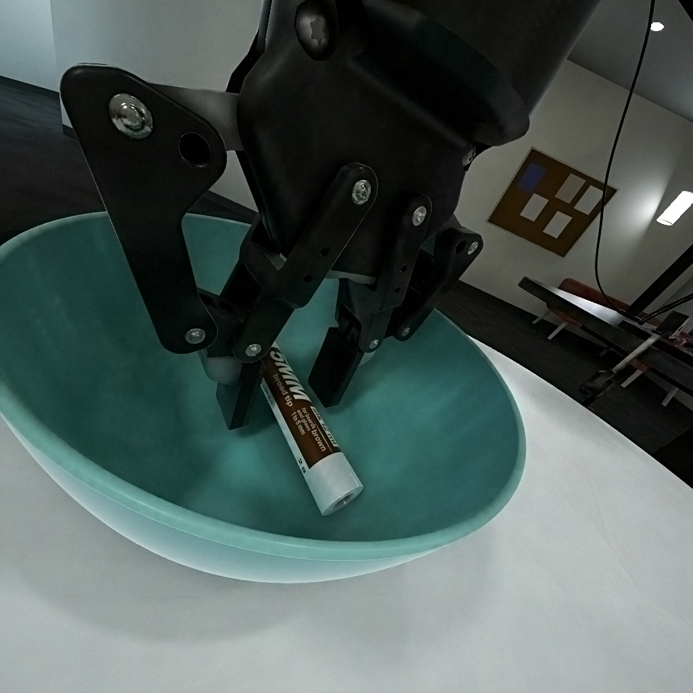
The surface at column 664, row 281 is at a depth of 61.1 centimeters.
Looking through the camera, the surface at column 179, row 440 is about 11.6 centimeters away.
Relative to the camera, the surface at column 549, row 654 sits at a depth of 10.7 centimeters.
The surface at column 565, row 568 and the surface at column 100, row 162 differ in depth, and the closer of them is the surface at column 100, row 162.
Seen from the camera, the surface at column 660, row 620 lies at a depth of 13.8 centimeters.
